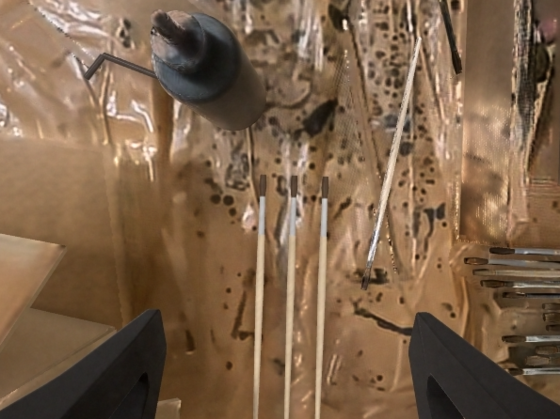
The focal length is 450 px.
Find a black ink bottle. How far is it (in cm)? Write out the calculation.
Pixel: (222, 67)
Edges: (164, 89), (241, 46)
Size in the image = √((241 − 164)² + (89 − 46)²) = 88 px
Physical size ≈ 4.5 cm
Depth = focal length × physical size / size in the image = 450 × 4.5 / 88 = 23.0 cm
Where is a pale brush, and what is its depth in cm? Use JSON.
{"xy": [291, 240], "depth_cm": 31.5}
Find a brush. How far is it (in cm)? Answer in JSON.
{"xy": [323, 288], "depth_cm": 31.5}
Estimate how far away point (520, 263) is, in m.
0.32
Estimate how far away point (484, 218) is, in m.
0.28
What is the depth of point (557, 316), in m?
0.32
